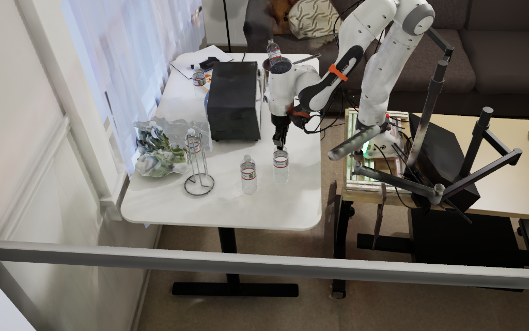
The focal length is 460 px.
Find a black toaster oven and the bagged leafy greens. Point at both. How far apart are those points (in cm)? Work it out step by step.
Black toaster oven: at (225, 107), depth ≈ 194.9 cm
Bagged leafy greens: at (161, 150), depth ≈ 194.1 cm
Difference in the image plane ≈ 32.4 cm
Depth difference = 194.9 - 194.1 = 0.8 cm
Total distance = √(difference in the image plane² + depth difference²) = √(32.4² + 0.8²) = 32.4 cm
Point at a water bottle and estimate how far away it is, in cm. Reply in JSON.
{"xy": [248, 171], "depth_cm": 176.4}
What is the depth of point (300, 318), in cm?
228.8
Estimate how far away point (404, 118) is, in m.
2.14
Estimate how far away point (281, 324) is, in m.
2.27
